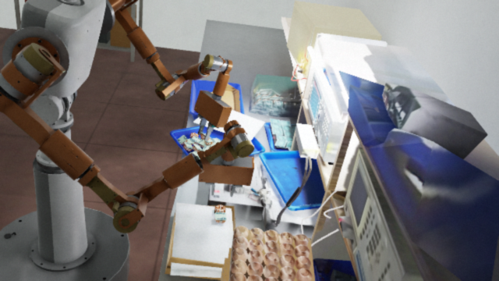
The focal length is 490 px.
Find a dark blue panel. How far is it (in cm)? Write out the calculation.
Pixel: (373, 108)
Opposite edges: (351, 120), (384, 105)
Apparent span = sqrt((384 - 351)^2 + (120 - 105)^2) = 36 px
Actual span ≈ 9.4 cm
Distance = focal length * actual span / apparent span = 490 * 9.4 / 36 = 127.9 cm
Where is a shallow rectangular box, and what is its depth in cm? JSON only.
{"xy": [191, 261], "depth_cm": 135.2}
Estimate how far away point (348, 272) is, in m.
1.490
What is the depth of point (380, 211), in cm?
99.4
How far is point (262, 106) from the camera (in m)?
2.296
